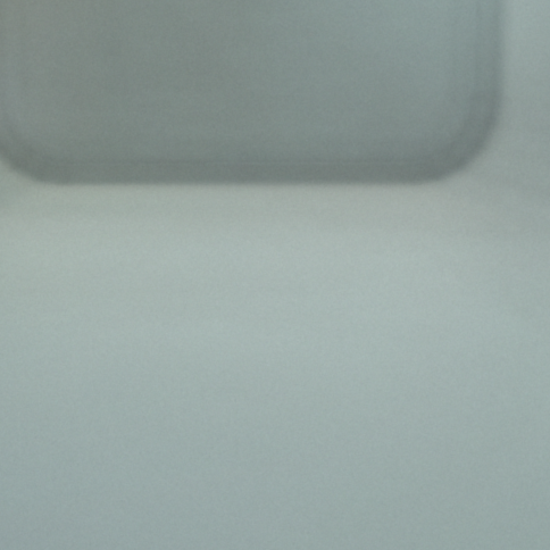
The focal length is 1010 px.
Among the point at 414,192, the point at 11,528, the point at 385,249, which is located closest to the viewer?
the point at 11,528

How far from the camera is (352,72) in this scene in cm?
34.0

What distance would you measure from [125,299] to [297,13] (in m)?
0.220

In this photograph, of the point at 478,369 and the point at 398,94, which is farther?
the point at 398,94

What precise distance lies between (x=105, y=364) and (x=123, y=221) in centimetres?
13.0

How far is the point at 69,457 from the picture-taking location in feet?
0.249

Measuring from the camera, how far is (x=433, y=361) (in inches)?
4.17

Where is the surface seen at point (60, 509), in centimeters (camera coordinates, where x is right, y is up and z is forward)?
(-1.4, -1.5, 6.6)

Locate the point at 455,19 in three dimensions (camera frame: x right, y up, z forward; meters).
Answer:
(0.060, 0.085, 0.338)

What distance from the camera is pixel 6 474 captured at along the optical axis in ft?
0.237

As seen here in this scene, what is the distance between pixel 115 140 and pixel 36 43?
42 mm

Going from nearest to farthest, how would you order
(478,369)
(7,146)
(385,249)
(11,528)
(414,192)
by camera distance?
(11,528)
(478,369)
(385,249)
(414,192)
(7,146)

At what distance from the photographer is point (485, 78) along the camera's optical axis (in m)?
0.337

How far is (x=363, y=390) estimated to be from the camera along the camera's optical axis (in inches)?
3.74

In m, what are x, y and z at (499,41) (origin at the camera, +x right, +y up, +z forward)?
(0.073, 0.076, 0.331)

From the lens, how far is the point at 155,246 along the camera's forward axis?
0.190m

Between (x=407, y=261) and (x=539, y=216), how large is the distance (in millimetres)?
70

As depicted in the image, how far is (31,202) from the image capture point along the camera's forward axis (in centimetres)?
27.3

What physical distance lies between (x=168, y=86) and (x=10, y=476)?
10.93 inches

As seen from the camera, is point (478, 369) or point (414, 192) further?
point (414, 192)

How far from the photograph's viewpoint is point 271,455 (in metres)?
0.077

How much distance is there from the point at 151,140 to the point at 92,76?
2.9 cm
